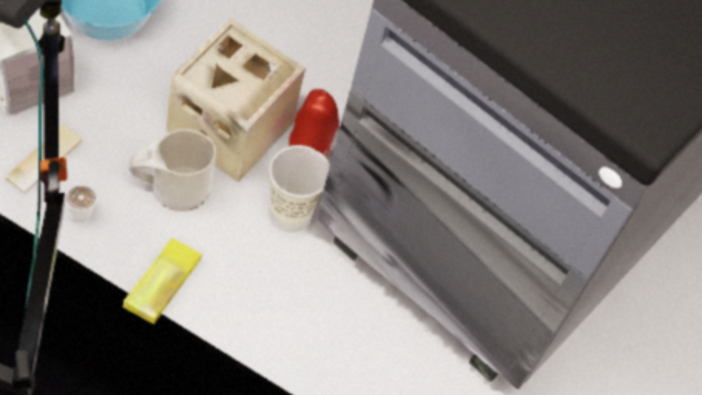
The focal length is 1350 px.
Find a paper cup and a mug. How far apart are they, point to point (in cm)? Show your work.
Paper cup: pixel (303, 168), depth ≈ 196.6 cm
Mug: pixel (179, 179), depth ≈ 191.3 cm
Difference in the image plane ≈ 17.6 cm
Depth difference = 196.6 − 191.3 = 5.3 cm
Distance = √(difference in the image plane² + depth difference²) = √(17.6² + 5.3²) = 18.4 cm
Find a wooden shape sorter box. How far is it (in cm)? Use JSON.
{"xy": [227, 133], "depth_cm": 206.7}
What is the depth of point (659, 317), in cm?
199.9
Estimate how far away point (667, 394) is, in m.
1.934
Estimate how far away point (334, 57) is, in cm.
217.4
